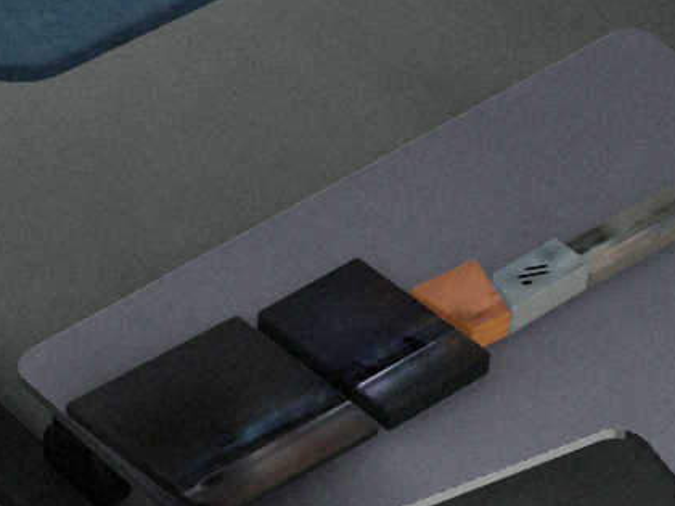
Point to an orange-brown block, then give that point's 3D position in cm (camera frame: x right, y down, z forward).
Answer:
(466, 285), at (12.2, 3.0, 393.9)

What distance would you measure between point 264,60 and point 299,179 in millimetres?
197

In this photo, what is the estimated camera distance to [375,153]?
4.40 m

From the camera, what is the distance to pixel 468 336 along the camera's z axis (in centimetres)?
390.7

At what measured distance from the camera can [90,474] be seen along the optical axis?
3938 mm

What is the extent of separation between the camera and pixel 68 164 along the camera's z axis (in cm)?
436.7

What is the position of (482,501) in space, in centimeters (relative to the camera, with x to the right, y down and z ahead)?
(14.1, 24.1, 403.1)

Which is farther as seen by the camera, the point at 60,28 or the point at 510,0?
the point at 510,0

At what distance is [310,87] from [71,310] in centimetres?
43.6

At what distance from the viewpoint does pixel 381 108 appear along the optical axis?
4458 millimetres

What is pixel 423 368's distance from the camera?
12.657 ft

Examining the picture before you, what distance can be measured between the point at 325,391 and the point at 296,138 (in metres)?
0.62

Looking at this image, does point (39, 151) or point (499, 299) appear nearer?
point (499, 299)

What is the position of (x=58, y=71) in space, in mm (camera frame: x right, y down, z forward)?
(-226, -147, 3364)

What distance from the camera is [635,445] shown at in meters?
4.10

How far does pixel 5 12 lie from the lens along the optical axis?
3379 mm

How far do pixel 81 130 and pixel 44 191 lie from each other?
0.10 meters

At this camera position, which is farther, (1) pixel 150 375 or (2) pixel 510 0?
(2) pixel 510 0

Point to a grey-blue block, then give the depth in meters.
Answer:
[534,293], 3.932 meters
